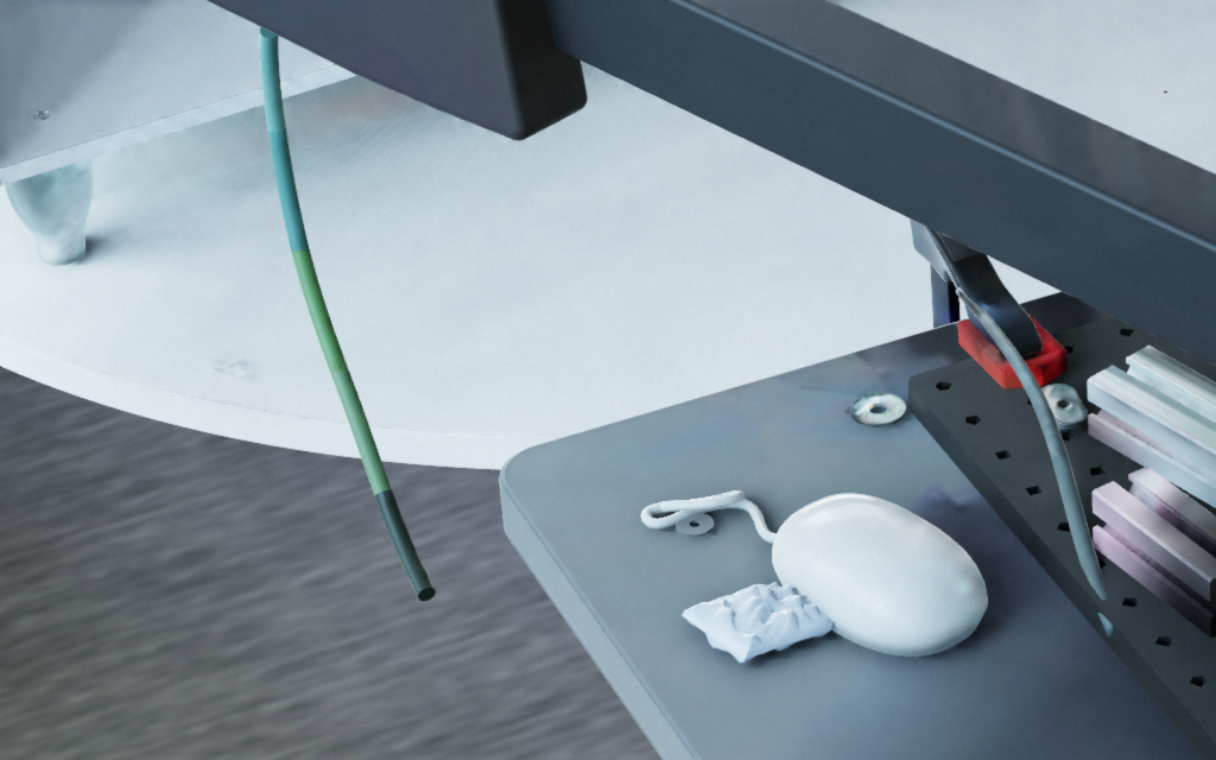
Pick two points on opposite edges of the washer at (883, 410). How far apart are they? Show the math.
True span ≈ 2.1 cm
Opposite edges: (850, 410), (906, 410)
Apparent span = 906 - 850 = 56 px
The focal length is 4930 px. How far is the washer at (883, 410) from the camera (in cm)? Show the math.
Depth = focal length * true span / apparent span = 4930 * 2.1 / 56 = 184.9 cm
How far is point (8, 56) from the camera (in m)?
2.277
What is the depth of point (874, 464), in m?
1.821
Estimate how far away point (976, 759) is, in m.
1.673
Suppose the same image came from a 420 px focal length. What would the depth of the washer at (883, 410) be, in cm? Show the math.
Depth = focal length * true span / apparent span = 420 * 2.1 / 56 = 15.8 cm
